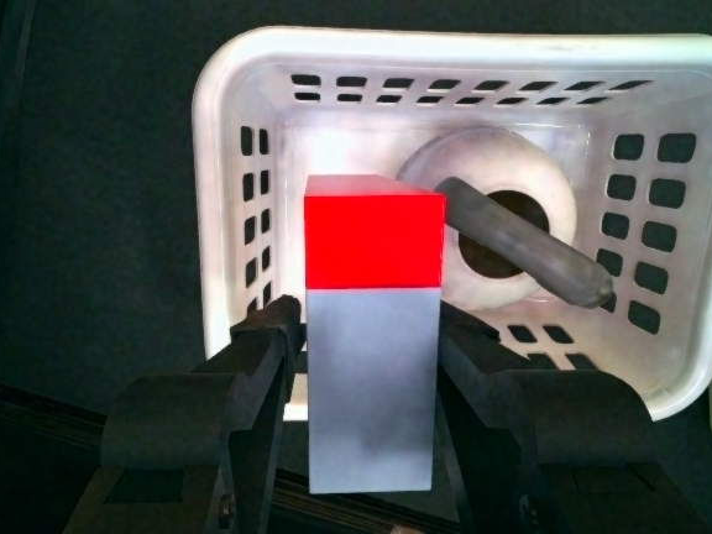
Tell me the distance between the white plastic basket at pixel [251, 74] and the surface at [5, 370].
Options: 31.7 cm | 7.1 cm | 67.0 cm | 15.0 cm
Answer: 31.7 cm
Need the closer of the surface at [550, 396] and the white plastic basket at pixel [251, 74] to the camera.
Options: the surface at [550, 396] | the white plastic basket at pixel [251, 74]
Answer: the surface at [550, 396]
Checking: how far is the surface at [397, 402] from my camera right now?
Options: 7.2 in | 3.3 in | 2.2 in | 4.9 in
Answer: 4.9 in
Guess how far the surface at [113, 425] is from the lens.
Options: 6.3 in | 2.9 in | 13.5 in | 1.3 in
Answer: 2.9 in
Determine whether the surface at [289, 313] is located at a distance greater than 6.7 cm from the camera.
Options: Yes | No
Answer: Yes
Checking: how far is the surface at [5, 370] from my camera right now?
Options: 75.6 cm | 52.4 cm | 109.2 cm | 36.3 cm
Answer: 36.3 cm
